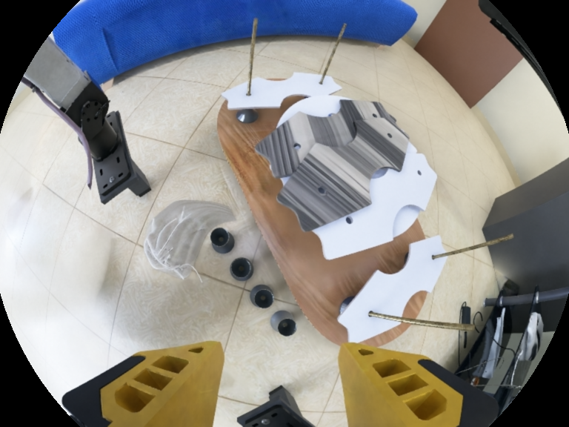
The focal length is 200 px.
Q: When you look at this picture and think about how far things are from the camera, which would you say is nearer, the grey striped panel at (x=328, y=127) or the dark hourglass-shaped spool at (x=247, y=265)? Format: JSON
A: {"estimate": "grey striped panel"}
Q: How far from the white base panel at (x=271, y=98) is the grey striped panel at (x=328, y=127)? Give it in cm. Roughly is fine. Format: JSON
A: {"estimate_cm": 17}
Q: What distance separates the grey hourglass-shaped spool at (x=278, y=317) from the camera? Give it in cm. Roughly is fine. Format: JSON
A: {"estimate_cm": 40}
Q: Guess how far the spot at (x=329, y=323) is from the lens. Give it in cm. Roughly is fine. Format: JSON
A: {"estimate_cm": 33}
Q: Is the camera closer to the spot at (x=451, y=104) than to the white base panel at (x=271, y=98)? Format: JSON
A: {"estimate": false}
